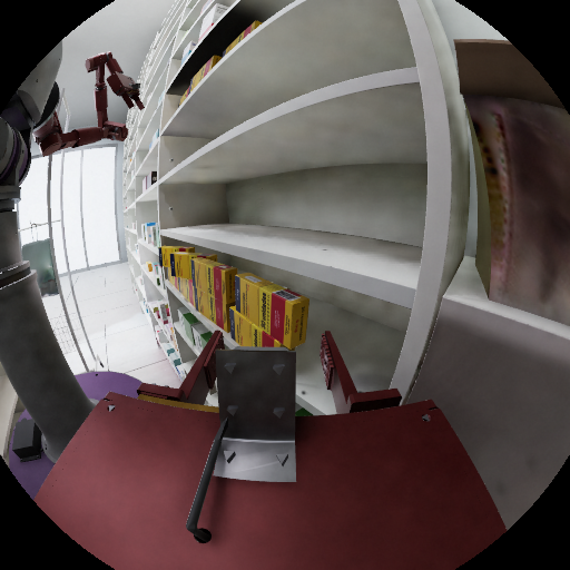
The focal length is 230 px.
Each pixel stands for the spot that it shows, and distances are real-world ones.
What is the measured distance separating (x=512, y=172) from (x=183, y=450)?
0.677 ft

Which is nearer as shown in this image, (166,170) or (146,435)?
(146,435)

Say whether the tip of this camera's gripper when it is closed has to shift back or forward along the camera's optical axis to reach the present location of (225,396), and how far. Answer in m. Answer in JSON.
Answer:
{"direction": "back", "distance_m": 0.102}

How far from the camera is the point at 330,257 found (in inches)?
7.86

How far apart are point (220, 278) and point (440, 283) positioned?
0.288 m

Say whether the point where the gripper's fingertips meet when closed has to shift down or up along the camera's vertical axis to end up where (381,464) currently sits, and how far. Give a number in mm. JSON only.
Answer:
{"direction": "down", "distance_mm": 17}

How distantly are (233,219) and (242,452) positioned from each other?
0.696 metres

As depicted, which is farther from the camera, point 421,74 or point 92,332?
point 92,332

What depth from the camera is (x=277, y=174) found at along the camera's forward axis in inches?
19.35

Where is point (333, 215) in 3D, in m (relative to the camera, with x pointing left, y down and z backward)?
(-0.093, -0.133, -0.418)

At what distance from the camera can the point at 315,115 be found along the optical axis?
161 millimetres

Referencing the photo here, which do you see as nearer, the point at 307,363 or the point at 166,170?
the point at 307,363

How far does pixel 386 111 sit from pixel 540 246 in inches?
5.83

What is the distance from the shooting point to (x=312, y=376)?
0.261 metres

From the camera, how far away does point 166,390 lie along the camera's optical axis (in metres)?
0.095

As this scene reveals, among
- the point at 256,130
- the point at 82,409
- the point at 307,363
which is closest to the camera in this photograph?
the point at 256,130

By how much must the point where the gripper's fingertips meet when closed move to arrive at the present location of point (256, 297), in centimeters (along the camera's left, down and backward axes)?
(2.3, -3.1, -9.3)

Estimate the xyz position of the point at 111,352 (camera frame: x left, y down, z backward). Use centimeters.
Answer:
(113.4, 44.1, -115.1)

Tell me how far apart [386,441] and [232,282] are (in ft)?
0.977

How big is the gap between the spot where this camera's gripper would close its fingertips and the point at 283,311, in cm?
5.9

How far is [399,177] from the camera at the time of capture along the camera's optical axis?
301 mm

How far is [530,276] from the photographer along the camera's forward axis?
0.252 ft

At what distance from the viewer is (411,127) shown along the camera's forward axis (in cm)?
15.3

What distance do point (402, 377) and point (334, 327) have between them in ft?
0.782

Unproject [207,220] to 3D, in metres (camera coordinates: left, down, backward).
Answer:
(0.238, -0.197, -0.658)

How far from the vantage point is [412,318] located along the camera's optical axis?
128mm

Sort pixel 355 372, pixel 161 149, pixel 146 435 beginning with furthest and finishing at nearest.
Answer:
pixel 161 149
pixel 355 372
pixel 146 435
